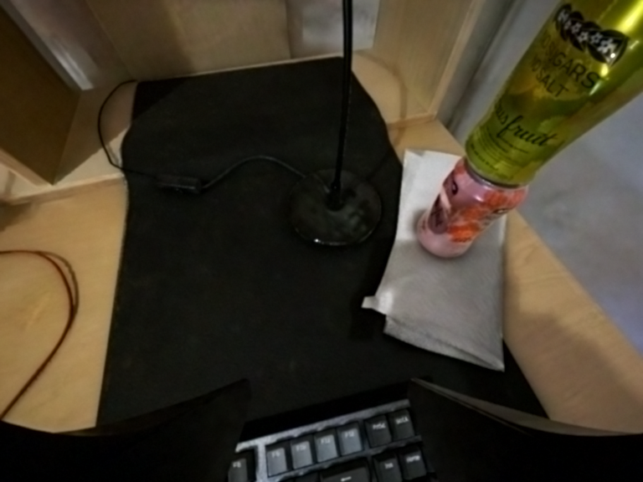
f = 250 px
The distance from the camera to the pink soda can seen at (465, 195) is 22 centimetres.
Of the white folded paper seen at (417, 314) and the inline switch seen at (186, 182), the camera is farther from the inline switch.
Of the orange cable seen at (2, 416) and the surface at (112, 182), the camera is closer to the orange cable seen at (2, 416).
